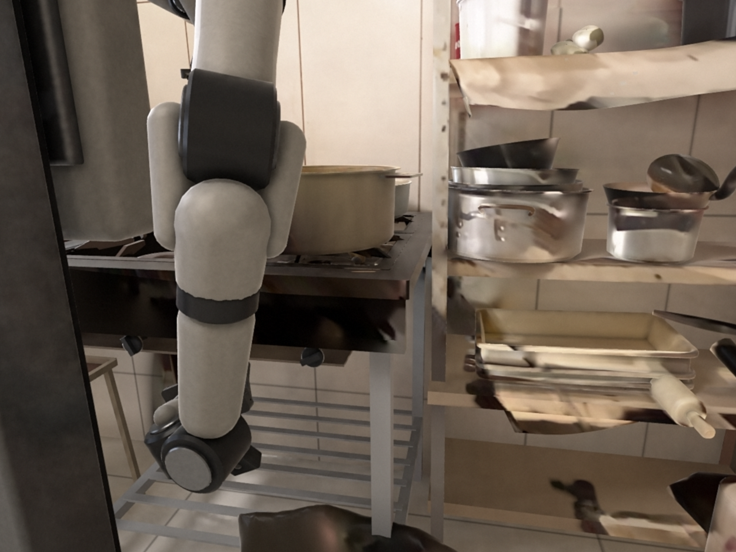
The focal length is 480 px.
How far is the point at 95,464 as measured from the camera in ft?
1.67

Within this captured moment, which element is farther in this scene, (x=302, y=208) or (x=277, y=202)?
(x=302, y=208)

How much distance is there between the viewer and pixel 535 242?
3.113ft

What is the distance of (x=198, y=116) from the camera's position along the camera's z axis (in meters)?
0.33

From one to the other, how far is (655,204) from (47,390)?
1.00m

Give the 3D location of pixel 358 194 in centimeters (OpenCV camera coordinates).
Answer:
(-1.4, -12.4, 73.4)

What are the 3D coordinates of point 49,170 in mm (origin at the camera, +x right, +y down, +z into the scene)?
(-298, -99, 451)

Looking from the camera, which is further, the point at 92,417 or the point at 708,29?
the point at 708,29

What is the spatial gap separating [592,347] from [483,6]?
2.700 ft

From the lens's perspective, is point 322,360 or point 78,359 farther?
point 322,360

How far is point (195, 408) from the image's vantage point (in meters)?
0.40

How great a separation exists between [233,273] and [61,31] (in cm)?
29.7

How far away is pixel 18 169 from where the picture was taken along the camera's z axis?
411 millimetres

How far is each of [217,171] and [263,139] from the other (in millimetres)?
41

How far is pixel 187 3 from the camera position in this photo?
0.70 m

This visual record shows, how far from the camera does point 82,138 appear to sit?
1.519ft

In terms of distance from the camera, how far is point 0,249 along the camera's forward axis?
1.304 ft
